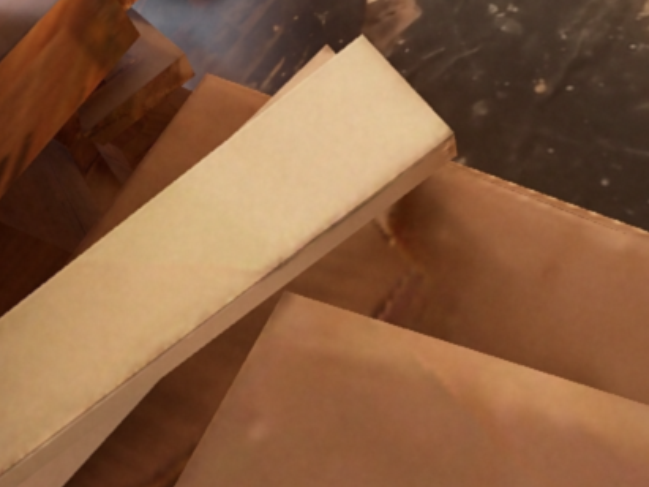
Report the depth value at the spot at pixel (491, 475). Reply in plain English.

The z-distance from the camera to the spot at pixel (491, 475) is 0.137 metres.

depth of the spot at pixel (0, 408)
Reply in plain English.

Seen from the camera, the spot at pixel (0, 408) lies at a depth of 0.206 metres.

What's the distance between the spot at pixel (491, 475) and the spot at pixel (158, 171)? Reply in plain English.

The spot at pixel (491, 475) and the spot at pixel (158, 171) are 0.234 metres apart.

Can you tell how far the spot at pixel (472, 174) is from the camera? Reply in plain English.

The spot at pixel (472, 174) has a depth from the camera of 0.219 metres.

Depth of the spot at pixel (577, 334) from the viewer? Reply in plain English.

Measured from the camera, the spot at pixel (577, 334) is 0.185 metres away.

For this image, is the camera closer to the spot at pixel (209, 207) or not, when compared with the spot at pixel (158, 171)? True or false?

true

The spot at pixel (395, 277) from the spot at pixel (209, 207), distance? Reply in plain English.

In the real scene, the spot at pixel (395, 277) and the spot at pixel (209, 207) are separated by 0.080 metres, point to point.

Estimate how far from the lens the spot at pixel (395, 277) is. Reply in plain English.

The distance between the lens and the spot at pixel (395, 277) is 0.218 metres.

